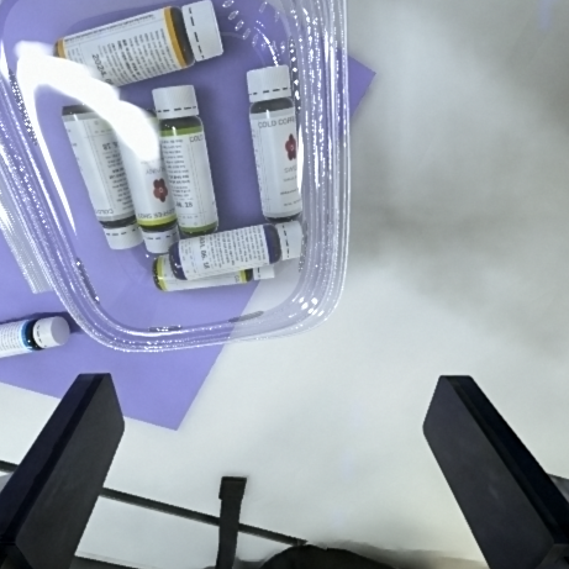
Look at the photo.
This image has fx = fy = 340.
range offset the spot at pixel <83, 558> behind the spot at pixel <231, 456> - 0.088 meters
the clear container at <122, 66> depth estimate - 0.126 meters
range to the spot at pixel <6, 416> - 0.293 meters
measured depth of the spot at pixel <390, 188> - 0.228 meters
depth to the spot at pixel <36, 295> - 0.236 meters
